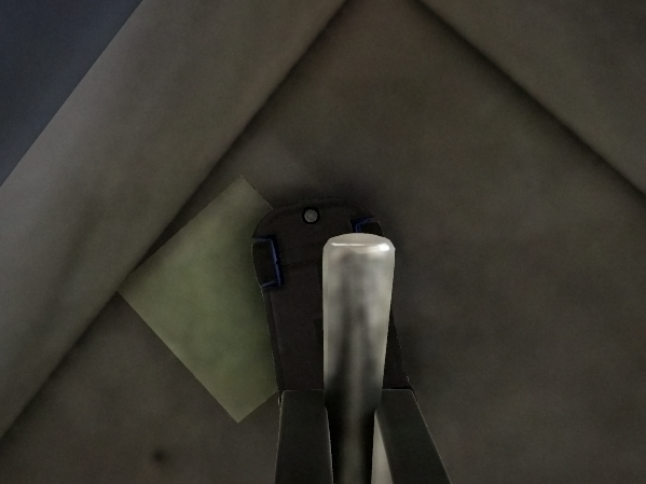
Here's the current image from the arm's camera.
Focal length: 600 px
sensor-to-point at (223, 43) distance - 107 mm
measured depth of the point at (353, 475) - 99 mm
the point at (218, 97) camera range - 127 mm
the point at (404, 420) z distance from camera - 89 mm
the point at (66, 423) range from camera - 182 mm
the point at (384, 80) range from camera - 161 mm
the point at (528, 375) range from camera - 169 mm
